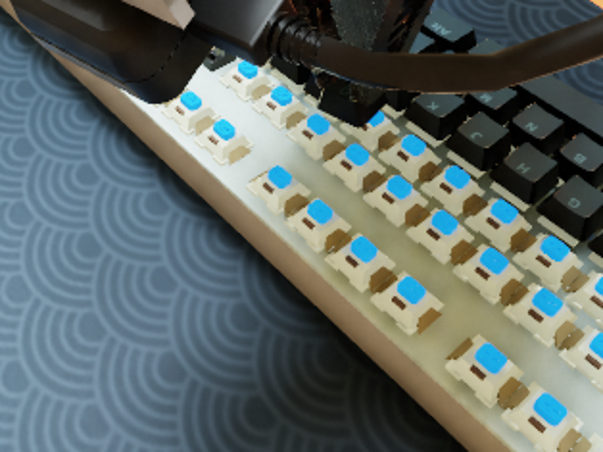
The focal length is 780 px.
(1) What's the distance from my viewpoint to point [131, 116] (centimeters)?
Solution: 31.0
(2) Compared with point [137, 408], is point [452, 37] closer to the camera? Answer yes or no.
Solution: No.
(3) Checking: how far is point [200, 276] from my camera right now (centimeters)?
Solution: 29.3
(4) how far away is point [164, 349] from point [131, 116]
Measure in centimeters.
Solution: 9.4
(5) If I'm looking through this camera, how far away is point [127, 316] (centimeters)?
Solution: 28.5
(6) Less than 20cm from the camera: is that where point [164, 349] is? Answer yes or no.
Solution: No.
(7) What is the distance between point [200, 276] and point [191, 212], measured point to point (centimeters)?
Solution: 2.8
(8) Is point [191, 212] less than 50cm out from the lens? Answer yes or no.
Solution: Yes.
